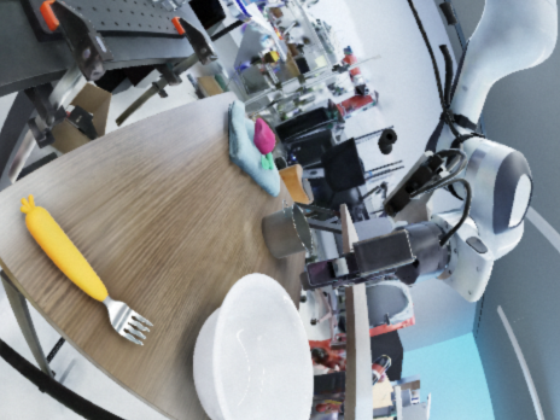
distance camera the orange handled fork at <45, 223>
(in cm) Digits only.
14.1
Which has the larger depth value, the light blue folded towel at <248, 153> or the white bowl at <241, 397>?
light blue folded towel
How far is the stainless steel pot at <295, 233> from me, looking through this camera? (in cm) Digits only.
48.5
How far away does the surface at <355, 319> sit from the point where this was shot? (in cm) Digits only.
39.9
